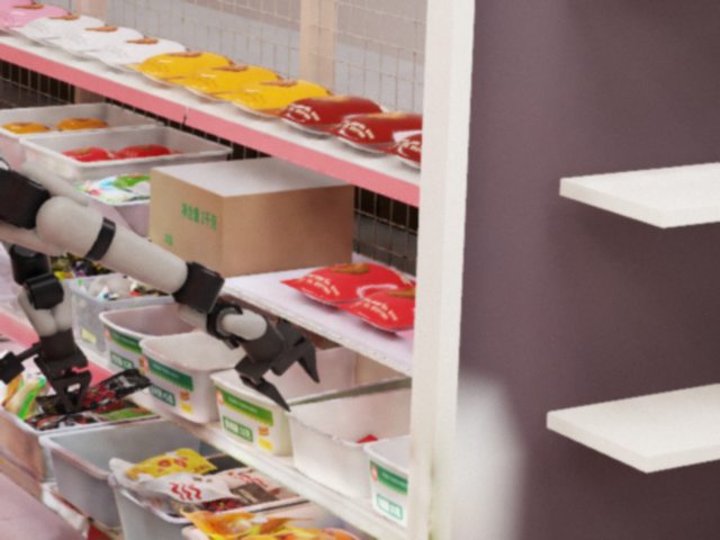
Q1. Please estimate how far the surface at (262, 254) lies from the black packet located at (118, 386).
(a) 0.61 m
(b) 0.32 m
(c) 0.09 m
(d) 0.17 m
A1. b

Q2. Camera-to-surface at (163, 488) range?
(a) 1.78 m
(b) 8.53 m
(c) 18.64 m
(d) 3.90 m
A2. d

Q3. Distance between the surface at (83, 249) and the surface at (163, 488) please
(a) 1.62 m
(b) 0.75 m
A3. b

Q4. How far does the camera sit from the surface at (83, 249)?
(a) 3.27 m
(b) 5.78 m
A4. a

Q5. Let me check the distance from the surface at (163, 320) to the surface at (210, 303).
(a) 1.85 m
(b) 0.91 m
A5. b

